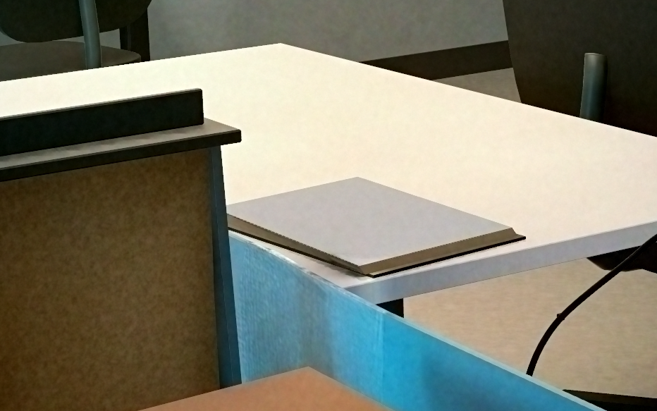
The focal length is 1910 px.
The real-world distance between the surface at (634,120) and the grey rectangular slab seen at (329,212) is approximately 0.8 metres.
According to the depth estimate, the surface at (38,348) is 1.7 metres from the camera.
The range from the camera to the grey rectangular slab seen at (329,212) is 2.1 metres.
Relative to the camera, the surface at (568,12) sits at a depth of 2.9 metres.
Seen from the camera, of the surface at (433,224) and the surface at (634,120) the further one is the surface at (634,120).
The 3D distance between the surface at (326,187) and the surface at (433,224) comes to 0.2 metres.
